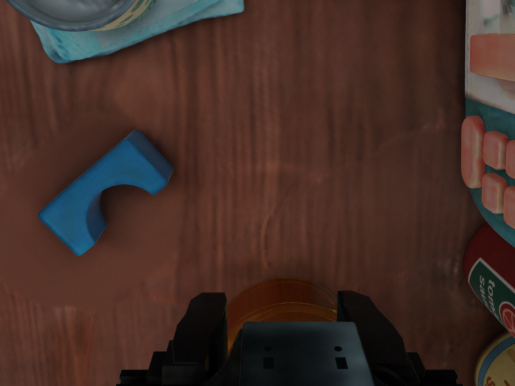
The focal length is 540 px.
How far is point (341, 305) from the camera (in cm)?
18.7
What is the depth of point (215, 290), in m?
0.33
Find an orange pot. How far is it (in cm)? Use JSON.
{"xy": [268, 291], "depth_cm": 30.8}
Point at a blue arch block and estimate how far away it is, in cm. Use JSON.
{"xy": [79, 220], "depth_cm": 28.0}
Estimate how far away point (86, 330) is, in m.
0.33
